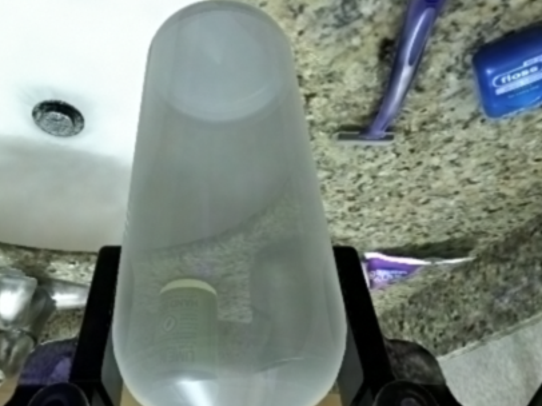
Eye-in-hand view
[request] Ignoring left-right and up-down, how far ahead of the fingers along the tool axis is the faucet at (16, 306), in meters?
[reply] roughly 0.121 m
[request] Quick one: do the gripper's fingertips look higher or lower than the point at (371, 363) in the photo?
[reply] higher
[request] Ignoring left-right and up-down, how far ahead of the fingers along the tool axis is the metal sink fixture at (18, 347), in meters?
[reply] roughly 0.133 m
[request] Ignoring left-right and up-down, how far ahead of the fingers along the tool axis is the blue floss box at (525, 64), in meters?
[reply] roughly 0.143 m
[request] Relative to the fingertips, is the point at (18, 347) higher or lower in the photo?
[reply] lower
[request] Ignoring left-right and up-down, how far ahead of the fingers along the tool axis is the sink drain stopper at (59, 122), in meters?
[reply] roughly 0.340 m
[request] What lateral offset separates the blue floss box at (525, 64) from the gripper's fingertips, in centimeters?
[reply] right 16.7 cm
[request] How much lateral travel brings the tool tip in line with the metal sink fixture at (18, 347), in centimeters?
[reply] left 20.1 cm
